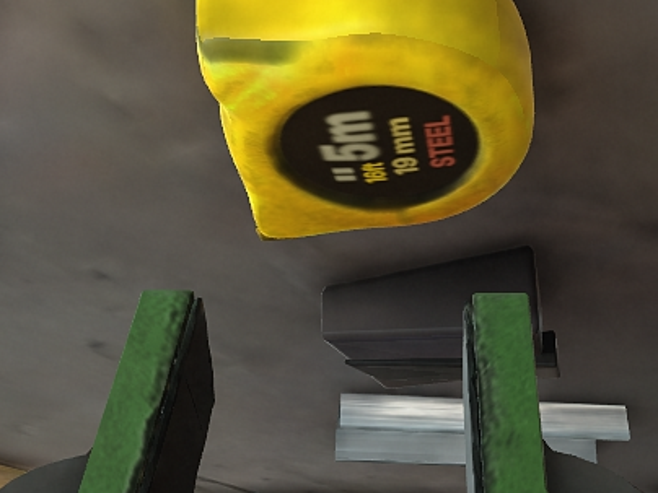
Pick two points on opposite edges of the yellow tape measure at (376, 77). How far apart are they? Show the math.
Real span ~ 6.3 cm
Opposite edges: (211, 91), (530, 65)
Span in the image = sqrt((530 - 211)**2 + (91 - 65)**2) = 320 px
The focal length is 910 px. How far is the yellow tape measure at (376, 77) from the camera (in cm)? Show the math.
Depth = focal length * real span / span in the image = 910 * 6.3 / 320 = 17.9 cm
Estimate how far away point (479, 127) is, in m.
0.183
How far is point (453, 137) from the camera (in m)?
0.185
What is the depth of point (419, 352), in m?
0.299
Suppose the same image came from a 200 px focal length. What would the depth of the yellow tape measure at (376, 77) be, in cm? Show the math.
Depth = focal length * real span / span in the image = 200 * 6.3 / 320 = 3.9 cm
